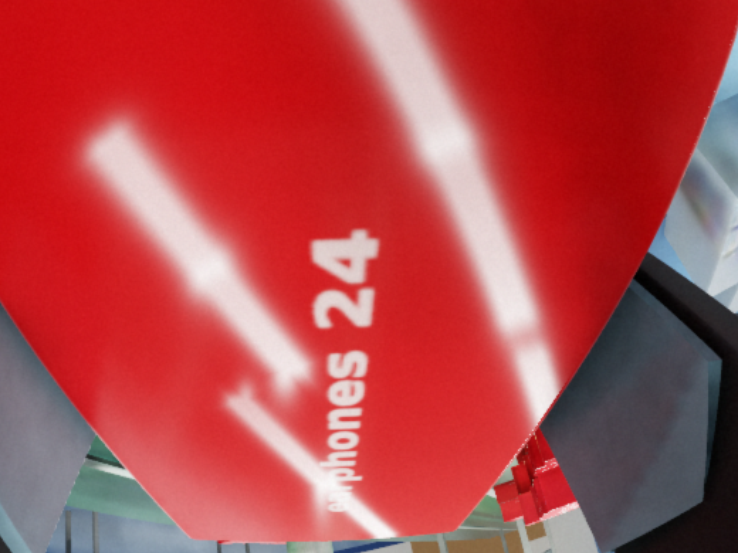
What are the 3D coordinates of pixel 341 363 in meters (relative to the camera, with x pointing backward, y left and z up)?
(-0.050, 0.003, -0.009)

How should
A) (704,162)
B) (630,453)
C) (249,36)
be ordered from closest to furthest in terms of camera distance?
(249,36) → (630,453) → (704,162)

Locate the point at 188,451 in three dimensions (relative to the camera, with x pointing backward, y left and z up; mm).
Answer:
(-63, 25, -25)

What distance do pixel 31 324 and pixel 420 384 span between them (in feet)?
0.14

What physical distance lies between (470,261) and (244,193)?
0.063 ft

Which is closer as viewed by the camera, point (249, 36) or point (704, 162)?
point (249, 36)

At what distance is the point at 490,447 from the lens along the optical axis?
0.07m

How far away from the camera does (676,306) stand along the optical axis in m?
0.04

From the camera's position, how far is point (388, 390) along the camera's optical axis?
0.178 feet

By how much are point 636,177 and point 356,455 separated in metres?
0.05

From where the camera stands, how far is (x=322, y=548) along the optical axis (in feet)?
1.48

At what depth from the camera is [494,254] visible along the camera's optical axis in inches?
1.59

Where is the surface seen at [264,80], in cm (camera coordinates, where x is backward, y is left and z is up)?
(-2.8, 0.6, 1.2)

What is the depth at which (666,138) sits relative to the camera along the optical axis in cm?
3.3

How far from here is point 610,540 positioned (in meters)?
0.05

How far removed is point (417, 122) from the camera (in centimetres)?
3.1

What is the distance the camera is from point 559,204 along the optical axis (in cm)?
3.7

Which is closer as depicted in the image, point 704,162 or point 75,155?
point 75,155

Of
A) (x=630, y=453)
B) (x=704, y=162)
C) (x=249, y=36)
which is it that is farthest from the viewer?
(x=704, y=162)

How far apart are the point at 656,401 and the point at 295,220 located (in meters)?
0.04

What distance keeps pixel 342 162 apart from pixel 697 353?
0.04 m

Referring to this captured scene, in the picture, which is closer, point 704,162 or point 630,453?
point 630,453

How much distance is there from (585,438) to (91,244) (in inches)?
2.29
